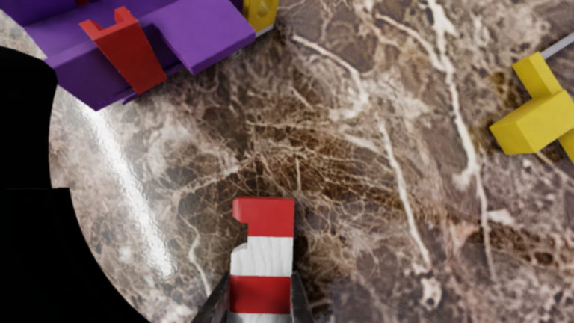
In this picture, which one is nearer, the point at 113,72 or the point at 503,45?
the point at 113,72

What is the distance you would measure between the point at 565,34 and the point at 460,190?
0.106 meters

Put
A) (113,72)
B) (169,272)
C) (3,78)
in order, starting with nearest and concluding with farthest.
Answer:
(3,78)
(113,72)
(169,272)

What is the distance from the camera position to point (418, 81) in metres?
0.117

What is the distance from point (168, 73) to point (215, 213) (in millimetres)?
72

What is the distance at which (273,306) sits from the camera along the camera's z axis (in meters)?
0.101

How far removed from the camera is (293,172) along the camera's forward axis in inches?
4.54

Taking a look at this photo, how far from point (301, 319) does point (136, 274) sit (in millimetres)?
95

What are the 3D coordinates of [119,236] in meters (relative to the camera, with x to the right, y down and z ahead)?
(-0.091, 0.041, 0.114)

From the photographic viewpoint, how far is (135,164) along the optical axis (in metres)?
0.115

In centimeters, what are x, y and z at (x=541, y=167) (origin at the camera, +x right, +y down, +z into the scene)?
(14.1, 0.4, 11.6)

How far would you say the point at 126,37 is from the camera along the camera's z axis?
6.8 cm

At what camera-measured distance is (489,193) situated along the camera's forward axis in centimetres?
11.6

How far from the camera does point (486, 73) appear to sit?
0.117 metres

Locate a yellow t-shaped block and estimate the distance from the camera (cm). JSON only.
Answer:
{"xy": [517, 125], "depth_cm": 10.0}

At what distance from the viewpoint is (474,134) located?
116 mm

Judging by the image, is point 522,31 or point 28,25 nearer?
point 28,25

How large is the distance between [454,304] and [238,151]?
0.474 feet
